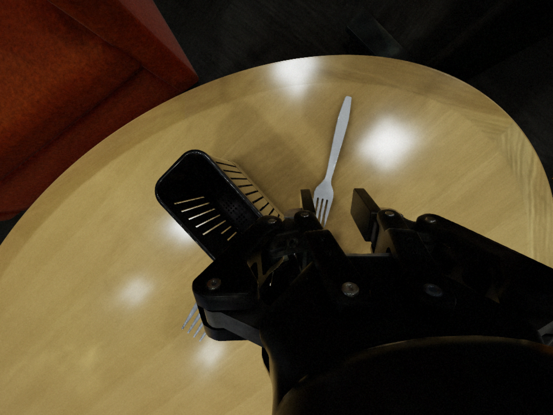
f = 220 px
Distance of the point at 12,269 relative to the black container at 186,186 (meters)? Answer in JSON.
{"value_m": 0.376}
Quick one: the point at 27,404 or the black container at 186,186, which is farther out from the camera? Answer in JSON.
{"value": "point at 27,404"}
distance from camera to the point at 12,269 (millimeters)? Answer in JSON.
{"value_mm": 367}
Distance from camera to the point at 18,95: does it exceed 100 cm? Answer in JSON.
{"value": false}
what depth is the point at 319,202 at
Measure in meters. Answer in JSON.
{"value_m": 0.289}
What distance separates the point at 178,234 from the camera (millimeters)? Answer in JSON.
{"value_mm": 326}
